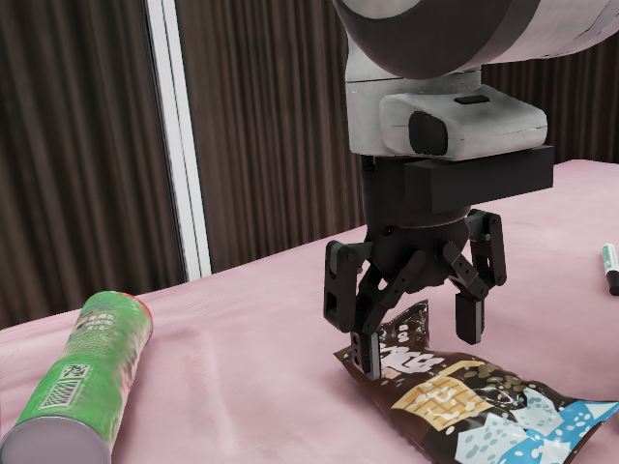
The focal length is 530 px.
Q1. how far away is the green chips can at (73, 390) from the surface at (416, 244)
Measure in millimetres.
A1. about 254 millimeters

Q2. depth of the green chips can at (73, 390)
Measure in millimetres.
A2. about 360 millimeters

Q3. Can you tell if the surface at (416, 244) is closer to the camera than the surface at (426, 332)?
A3. yep

Q4. I need to know: is the surface at (617, 144) over 3000 millimeters from the camera?
A4. nope

Q5. Quick check: how far is the surface at (80, 417) from the surface at (617, 144) in millimetres?
A5. about 1403 millimeters

Q6. what's the gap in depth from the surface at (80, 417) to the surface at (131, 101)
Measure in millimetres.
A6. about 336 millimeters

Q7. Work out how far the surface at (53, 25) is from the camera's viewpoint. Measure in millimetres.
A7. about 591 millimeters

